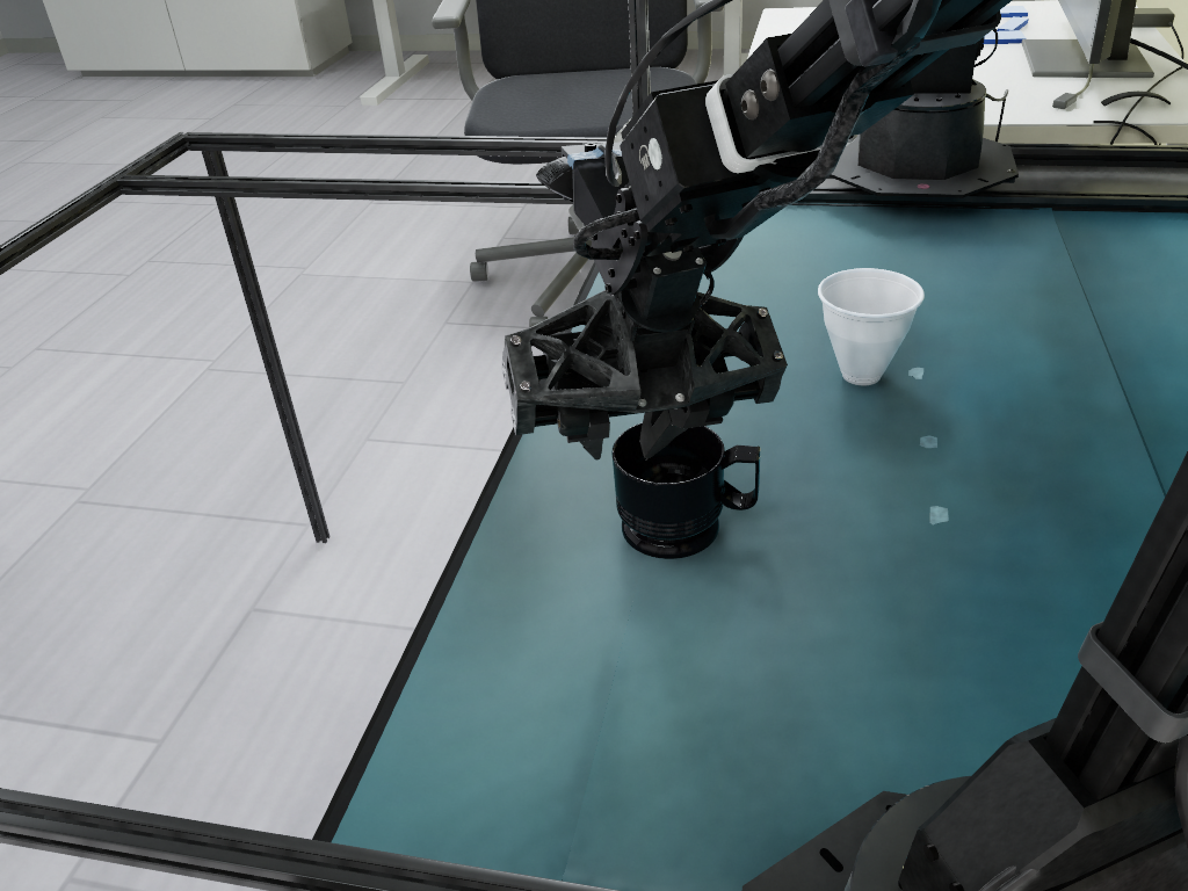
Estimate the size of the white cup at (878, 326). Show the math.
Actual span ≈ 8.3 cm
Opposite edges: (865, 268), (887, 365)
Apparent span = sqrt((887 - 865)^2 + (365 - 268)^2) = 99 px
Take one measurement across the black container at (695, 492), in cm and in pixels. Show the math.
Actual span ≈ 9.7 cm
Opposite edges: (614, 490), (758, 490)
Apparent span = 758 - 614 = 144 px
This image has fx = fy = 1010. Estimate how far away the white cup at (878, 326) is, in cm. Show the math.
Distance from the camera = focal length * actual span / apparent span = 1010 * 8.3 / 99 = 84.7 cm
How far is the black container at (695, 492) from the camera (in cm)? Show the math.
Distance from the camera = focal length * actual span / apparent span = 1010 * 9.7 / 144 = 68.0 cm
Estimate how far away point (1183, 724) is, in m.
0.231
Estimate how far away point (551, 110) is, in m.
2.296
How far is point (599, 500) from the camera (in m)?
0.730
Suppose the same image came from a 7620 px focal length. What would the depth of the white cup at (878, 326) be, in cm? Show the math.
Distance from the camera = focal length * actual span / apparent span = 7620 * 8.3 / 99 = 638.8 cm
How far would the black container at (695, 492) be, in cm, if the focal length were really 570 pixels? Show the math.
Distance from the camera = focal length * actual span / apparent span = 570 * 9.7 / 144 = 38.4 cm
